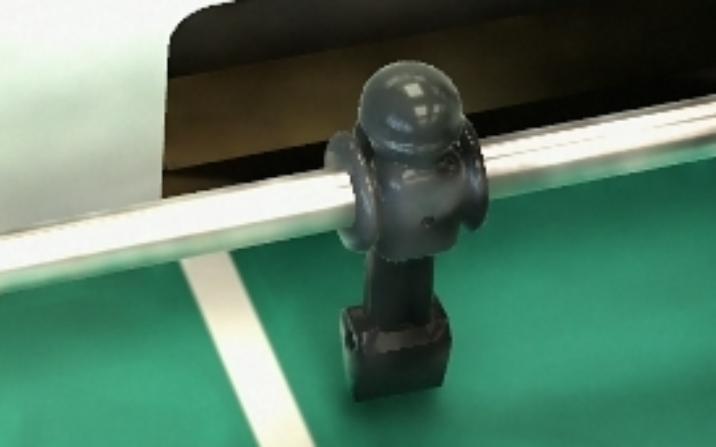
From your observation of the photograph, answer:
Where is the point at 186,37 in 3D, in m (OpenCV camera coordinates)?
(-0.050, -0.054, 1.481)

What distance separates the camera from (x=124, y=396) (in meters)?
1.336

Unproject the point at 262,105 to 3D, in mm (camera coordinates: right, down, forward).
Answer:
(-28, -34, 1479)

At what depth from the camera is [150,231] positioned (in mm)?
1265

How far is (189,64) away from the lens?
1.489 m

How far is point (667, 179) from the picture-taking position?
140.9cm

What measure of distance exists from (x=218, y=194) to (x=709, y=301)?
168 millimetres

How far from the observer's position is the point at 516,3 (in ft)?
4.977

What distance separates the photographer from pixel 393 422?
1336mm

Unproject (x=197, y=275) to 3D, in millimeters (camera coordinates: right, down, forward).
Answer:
(-44, 14, 1370)

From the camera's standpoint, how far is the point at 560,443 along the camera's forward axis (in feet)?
4.378

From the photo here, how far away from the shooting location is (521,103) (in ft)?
4.879

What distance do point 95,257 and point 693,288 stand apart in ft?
0.643

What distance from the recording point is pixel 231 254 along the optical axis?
1376 millimetres

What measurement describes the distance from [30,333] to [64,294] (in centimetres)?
1.7
